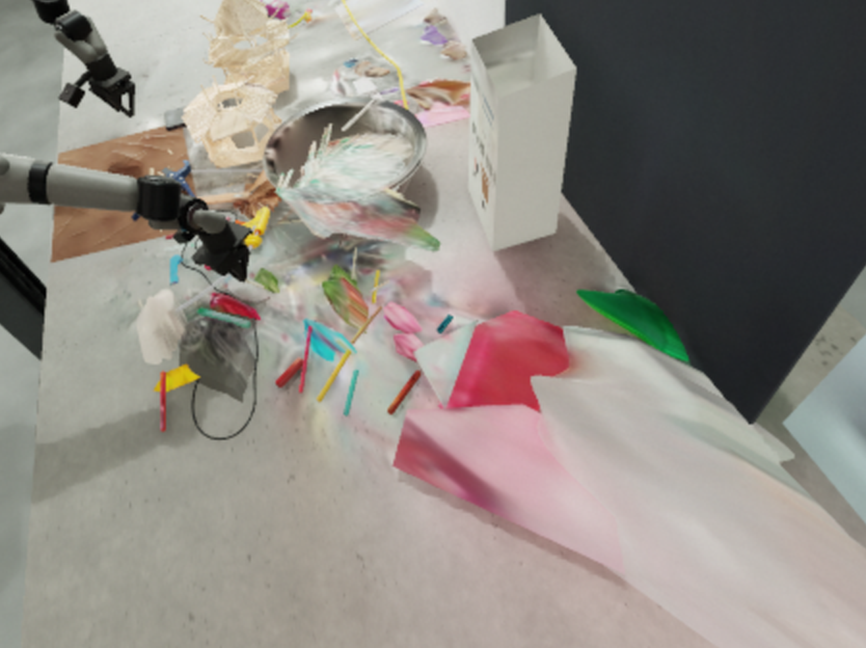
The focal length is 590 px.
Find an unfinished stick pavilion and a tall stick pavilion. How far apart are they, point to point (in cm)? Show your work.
Unfinished stick pavilion: pixel (199, 126), depth ≈ 129.1 cm
Tall stick pavilion: pixel (238, 24), depth ≈ 138.0 cm
Gap in the image plane ≈ 27.4 cm
Depth gap = 138.0 - 129.1 = 8.9 cm
Straight-line distance = sqrt(gap in the image plane^2 + depth gap^2) = sqrt(27.4^2 + 8.9^2) = 28.8 cm
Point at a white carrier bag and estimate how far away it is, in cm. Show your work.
Position in the image: (510, 176)
Edge pixels: (519, 242), (524, 19)
Size in pixels = sqrt((524 - 519)^2 + (242 - 19)^2) = 223 px
True size ≈ 38.1 cm
Distance from the camera = focal length * true size / size in pixels = 590 * 38.1 / 223 = 100.8 cm
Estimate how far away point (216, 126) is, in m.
1.286
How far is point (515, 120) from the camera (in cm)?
88.6
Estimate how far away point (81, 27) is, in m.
1.208
